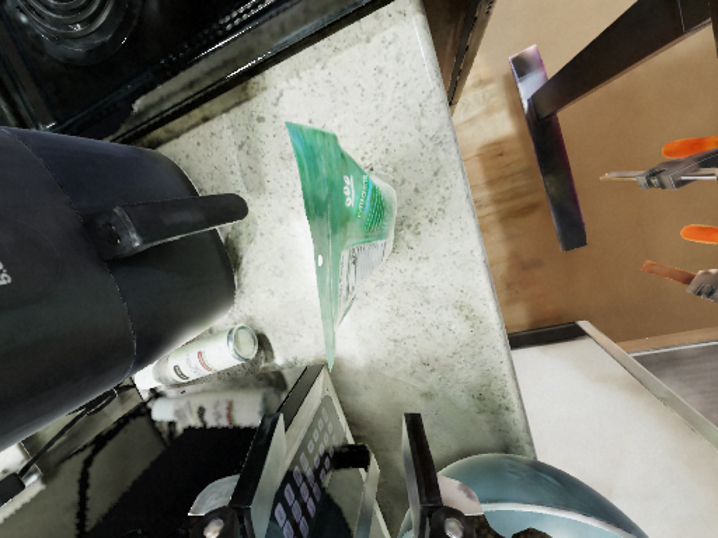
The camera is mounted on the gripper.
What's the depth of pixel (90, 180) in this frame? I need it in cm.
Pixel (90, 180) sits about 26.2 cm away.
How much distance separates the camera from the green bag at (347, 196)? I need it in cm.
20.4 cm, roughly.
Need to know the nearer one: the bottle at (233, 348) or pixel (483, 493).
Pixel (483, 493) is the nearer one.
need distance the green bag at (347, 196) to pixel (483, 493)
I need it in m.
Straight line: 0.311 m.
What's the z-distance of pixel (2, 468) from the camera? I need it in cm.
35.1 cm or so.
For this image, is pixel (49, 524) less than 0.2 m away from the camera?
No.
